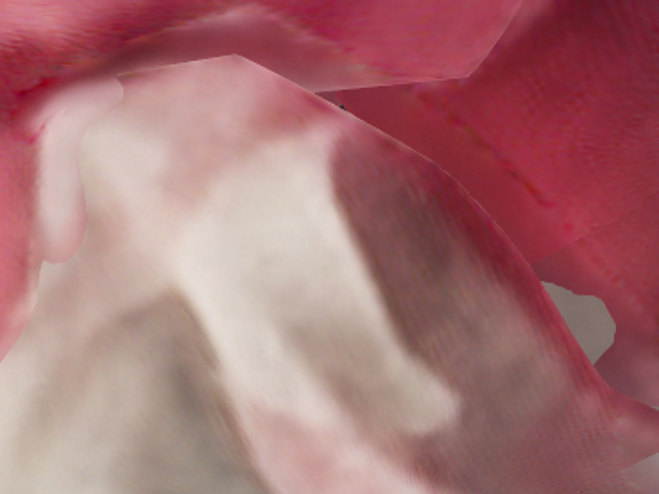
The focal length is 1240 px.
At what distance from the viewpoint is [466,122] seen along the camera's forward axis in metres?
0.130

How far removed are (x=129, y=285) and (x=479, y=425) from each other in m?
0.037

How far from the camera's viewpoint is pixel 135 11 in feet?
0.365

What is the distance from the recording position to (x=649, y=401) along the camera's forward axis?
5.44 inches

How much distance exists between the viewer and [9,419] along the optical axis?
0.404 feet

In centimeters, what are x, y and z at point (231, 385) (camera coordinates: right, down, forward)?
(-0.9, 1.3, 11.4)

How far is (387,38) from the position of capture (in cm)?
11.9

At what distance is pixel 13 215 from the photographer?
11.6 cm

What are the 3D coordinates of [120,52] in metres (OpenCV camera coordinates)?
(-0.019, -0.018, 0.114)

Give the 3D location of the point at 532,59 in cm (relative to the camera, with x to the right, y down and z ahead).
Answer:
(2.0, -1.8, 12.3)

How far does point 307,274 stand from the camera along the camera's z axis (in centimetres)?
10.6

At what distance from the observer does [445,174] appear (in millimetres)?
110

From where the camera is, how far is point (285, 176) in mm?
104
